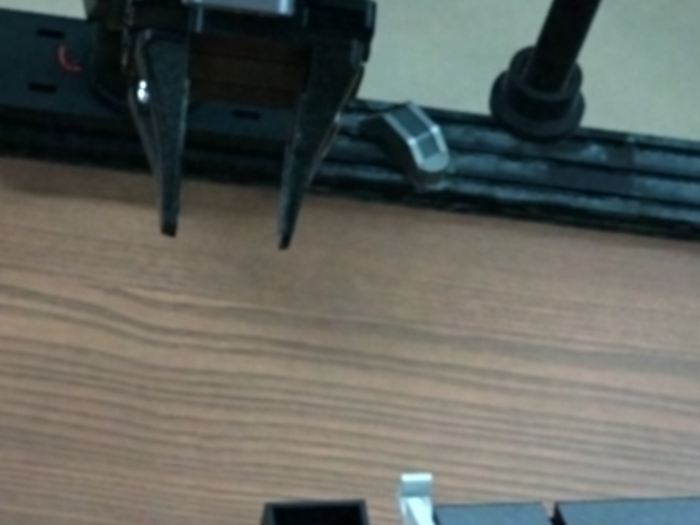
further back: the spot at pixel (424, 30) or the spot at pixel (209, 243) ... the spot at pixel (424, 30)
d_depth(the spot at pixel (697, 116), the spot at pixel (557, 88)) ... 114 cm
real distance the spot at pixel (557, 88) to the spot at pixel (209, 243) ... 21 cm
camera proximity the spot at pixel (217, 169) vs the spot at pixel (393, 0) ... the spot at pixel (217, 169)
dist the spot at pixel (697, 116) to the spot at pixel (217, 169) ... 123 cm
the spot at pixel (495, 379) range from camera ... 149 cm
